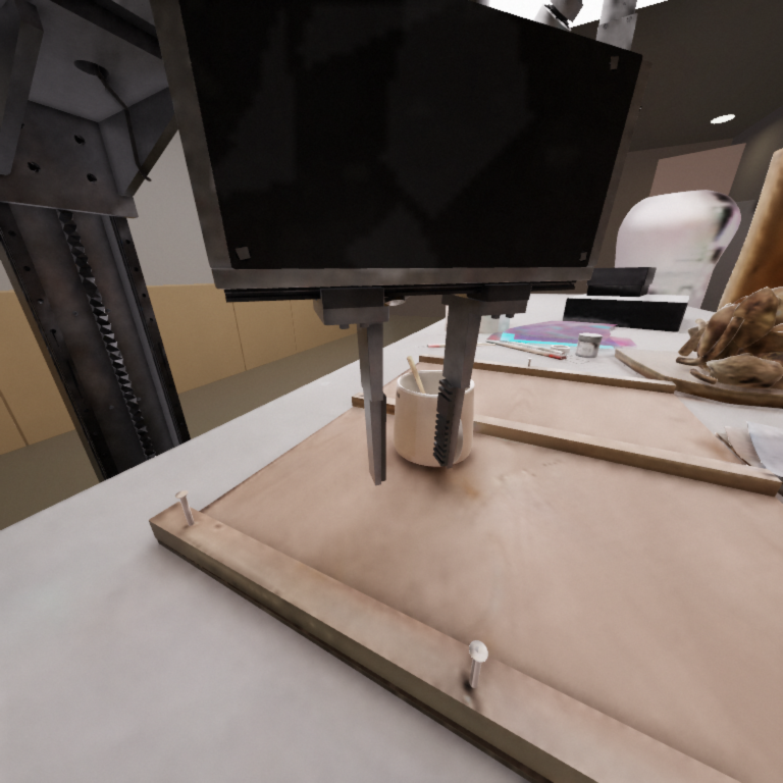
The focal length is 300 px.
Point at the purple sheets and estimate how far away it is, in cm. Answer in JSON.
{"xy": [527, 332], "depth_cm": 98.3}
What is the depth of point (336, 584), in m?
0.178
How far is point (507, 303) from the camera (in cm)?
13.5
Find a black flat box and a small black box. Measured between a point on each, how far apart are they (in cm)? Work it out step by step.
Black flat box: at (670, 320), depth ≈ 101.6 cm
Small black box: at (613, 280), depth ≈ 124.0 cm
Offset in the image plane ≈ 21.9 cm
Depth offset = 124.0 - 101.6 = 22.4 cm
Distance = sqrt(offset in the image plane^2 + depth offset^2) = sqrt(21.9^2 + 22.4^2) = 31.3 cm
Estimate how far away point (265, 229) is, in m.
0.092
